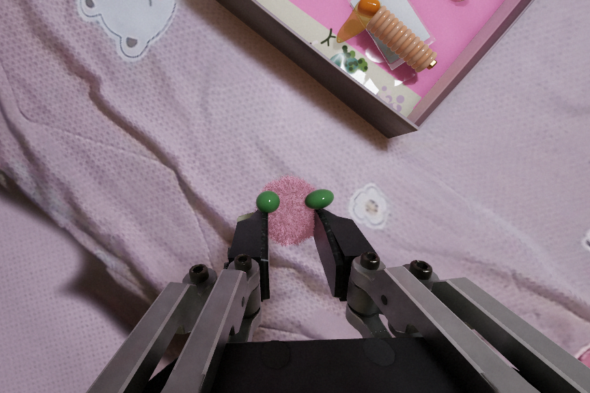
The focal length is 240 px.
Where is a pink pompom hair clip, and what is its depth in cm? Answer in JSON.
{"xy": [287, 203], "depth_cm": 11.6}
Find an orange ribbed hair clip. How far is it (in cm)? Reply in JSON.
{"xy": [367, 15], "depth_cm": 18.9}
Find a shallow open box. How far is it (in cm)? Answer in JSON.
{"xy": [308, 53], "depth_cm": 17.9}
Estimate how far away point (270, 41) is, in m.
0.210
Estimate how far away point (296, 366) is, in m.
0.045
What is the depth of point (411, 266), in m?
0.067
